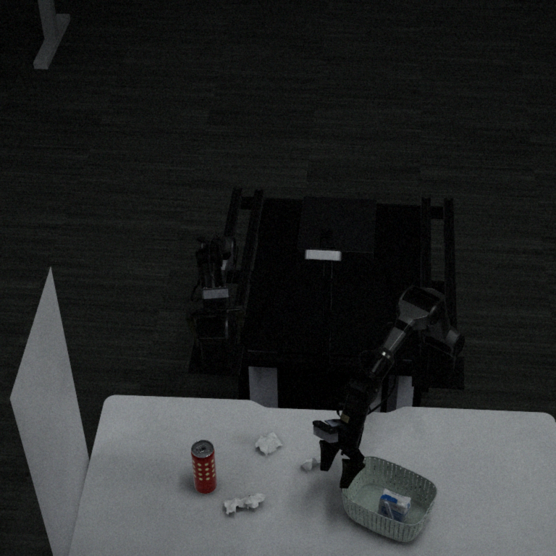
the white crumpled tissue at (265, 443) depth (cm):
290
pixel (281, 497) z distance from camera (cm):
280
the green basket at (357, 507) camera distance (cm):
267
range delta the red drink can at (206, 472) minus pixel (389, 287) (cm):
-62
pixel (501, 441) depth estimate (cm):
292
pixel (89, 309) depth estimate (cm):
439
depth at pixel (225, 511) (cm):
277
